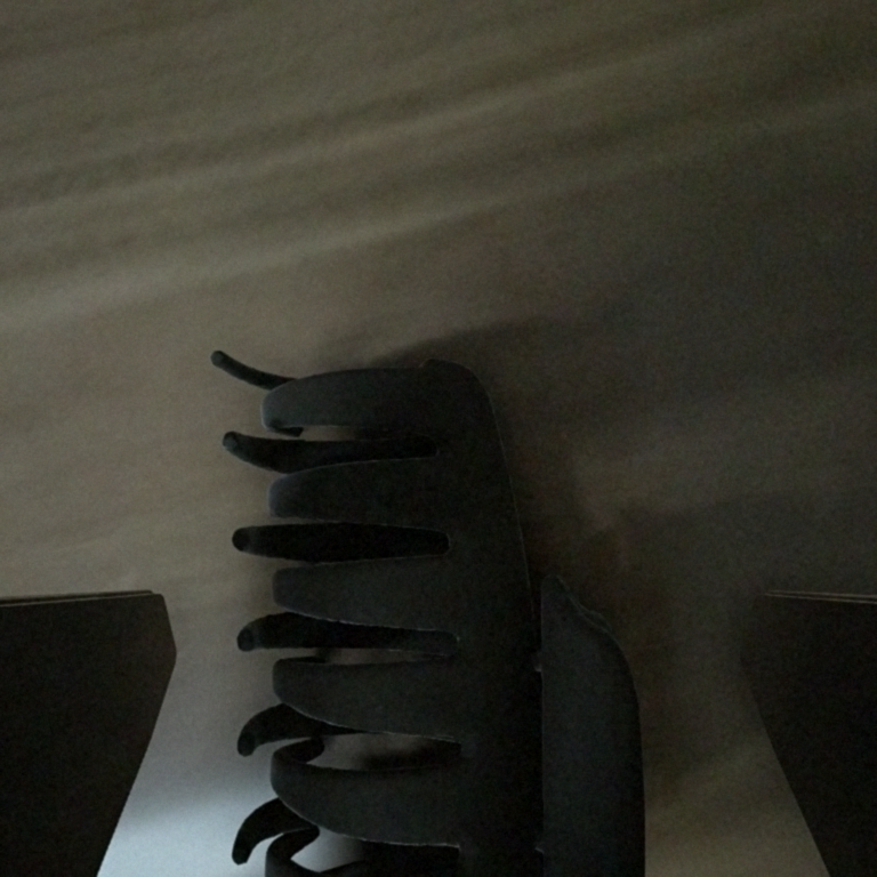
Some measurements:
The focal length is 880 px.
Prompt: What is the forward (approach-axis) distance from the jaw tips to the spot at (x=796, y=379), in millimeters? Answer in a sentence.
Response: The spot at (x=796, y=379) lies ahead of the gripper tips, along the gripper axis, by 42 mm.

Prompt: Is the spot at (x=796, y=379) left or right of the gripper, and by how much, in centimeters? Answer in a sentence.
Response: With respect to the gripper tips, the lateral displacement of the spot at (x=796, y=379) is 5.5 cm right.

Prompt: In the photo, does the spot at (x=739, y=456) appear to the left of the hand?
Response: no

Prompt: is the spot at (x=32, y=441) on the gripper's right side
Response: no

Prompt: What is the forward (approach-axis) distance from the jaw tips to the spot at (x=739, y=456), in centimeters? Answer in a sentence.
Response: Moving straight along its axis, the tool tip reaches the level of the spot at (x=739, y=456) after 3.4 cm.

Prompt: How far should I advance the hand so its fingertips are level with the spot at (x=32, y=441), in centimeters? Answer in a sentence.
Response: The forward distance from the fingertips along the approach axis to the spot at (x=32, y=441) is 3.5 cm.

